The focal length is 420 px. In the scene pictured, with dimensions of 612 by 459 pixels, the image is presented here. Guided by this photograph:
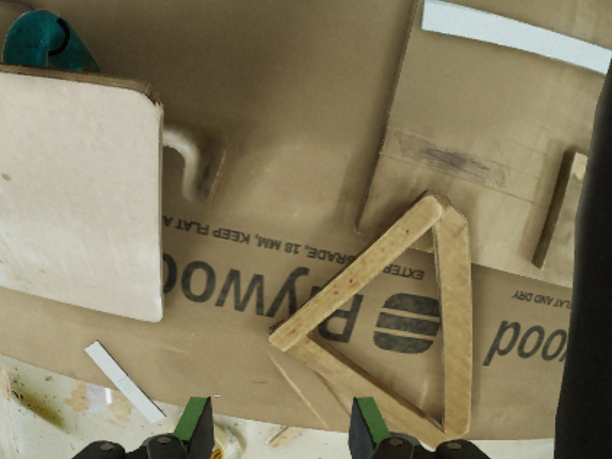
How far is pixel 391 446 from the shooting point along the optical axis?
0.12 meters

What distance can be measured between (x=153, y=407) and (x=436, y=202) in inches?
16.30

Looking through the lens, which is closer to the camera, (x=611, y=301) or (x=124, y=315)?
(x=611, y=301)

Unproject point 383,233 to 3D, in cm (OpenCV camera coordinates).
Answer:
(7.1, 0.3, 38.8)

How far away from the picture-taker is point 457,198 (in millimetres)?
407

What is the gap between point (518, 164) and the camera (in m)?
0.40

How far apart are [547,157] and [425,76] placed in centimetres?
16.2

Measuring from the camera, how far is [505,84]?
1.235 feet

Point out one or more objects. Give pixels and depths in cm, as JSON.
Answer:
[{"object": "wooden triangle", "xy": [422, 214], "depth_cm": 36.9}, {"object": "long white strip", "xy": [554, 45], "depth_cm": 35.6}]

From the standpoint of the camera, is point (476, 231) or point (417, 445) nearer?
point (417, 445)

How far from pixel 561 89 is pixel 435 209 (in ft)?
0.67

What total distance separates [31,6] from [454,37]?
435 mm

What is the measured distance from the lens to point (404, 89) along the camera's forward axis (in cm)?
37.6

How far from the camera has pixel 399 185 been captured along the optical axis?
15.81 inches

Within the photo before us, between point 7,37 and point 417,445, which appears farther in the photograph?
point 7,37

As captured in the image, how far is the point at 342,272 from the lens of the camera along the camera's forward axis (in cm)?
40.0

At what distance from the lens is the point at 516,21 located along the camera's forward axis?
354 millimetres

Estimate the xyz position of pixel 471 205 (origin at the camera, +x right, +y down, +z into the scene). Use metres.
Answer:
(0.169, -0.024, 0.410)
